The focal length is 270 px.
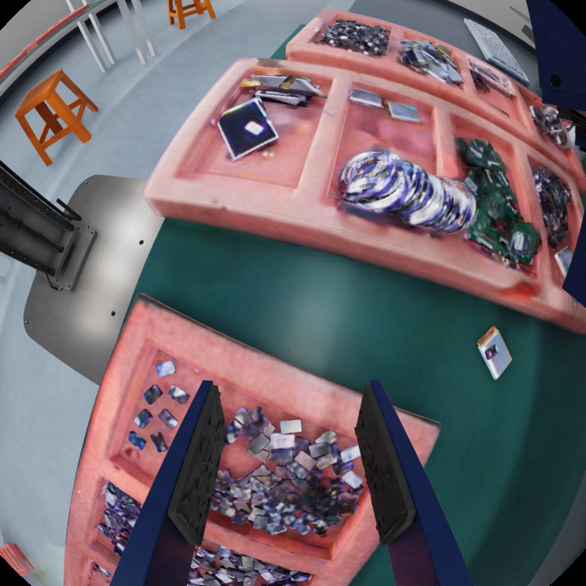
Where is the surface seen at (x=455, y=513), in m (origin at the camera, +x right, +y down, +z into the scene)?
(0.143, 0.193, 0.149)

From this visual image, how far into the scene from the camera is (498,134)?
8.27 inches

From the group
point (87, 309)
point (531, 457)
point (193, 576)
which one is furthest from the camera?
point (87, 309)

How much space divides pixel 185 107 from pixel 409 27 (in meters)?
1.234

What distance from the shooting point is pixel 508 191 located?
196mm

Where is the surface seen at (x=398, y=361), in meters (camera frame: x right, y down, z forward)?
(0.077, 0.050, 0.183)

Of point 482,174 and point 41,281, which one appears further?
point 41,281

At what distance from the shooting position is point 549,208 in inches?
7.37

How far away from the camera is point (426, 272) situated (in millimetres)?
186

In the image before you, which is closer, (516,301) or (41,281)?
(516,301)

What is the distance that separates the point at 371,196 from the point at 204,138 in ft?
0.478

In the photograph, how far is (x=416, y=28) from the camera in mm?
369

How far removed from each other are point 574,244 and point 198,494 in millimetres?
412

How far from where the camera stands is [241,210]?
17.6 centimetres

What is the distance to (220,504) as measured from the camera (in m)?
0.133

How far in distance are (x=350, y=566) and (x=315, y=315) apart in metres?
0.189

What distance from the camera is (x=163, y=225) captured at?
0.205 m
